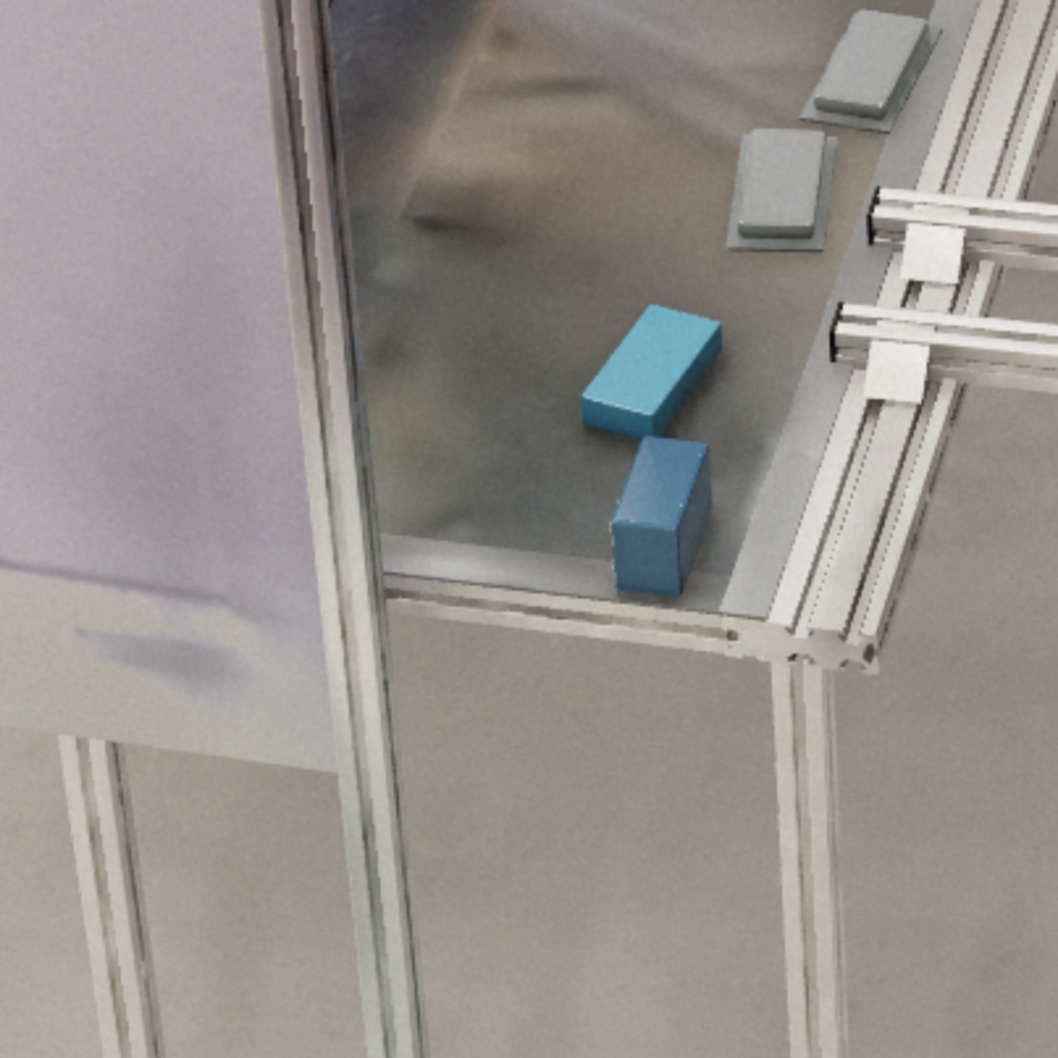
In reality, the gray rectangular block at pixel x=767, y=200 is 0.2 ft wide.
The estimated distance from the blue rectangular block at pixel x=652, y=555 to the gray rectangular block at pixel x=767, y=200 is 1.2 ft.
